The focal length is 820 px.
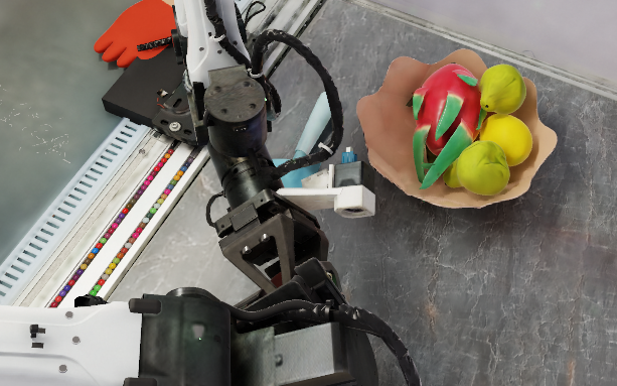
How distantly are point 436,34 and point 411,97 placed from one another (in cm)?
15.7

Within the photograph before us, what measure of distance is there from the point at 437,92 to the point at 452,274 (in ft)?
0.750

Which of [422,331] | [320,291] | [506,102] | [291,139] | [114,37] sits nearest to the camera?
[320,291]

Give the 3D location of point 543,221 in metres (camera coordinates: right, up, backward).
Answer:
(0.297, -0.036, -1.018)

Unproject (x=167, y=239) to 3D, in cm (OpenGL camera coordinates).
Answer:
(-17.0, -5.5, -101.0)

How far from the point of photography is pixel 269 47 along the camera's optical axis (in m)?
1.184

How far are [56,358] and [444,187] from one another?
0.623 meters

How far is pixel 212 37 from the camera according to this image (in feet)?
2.637

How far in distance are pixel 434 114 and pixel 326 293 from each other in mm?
401

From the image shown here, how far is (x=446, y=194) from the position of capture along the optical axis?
101.3 centimetres

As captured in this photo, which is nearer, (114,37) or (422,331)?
(422,331)

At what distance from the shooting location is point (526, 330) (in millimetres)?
939

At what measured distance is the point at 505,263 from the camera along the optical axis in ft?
3.234

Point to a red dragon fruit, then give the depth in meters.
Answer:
[458,98], 0.998 meters

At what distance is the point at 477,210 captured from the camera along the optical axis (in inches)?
40.46

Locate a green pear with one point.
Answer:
(480, 172)

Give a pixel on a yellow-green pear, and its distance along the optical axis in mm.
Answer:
(498, 81), 1011 mm

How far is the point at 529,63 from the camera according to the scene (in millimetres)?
1232

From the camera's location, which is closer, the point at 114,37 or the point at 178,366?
the point at 178,366

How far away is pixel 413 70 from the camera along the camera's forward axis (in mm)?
1084
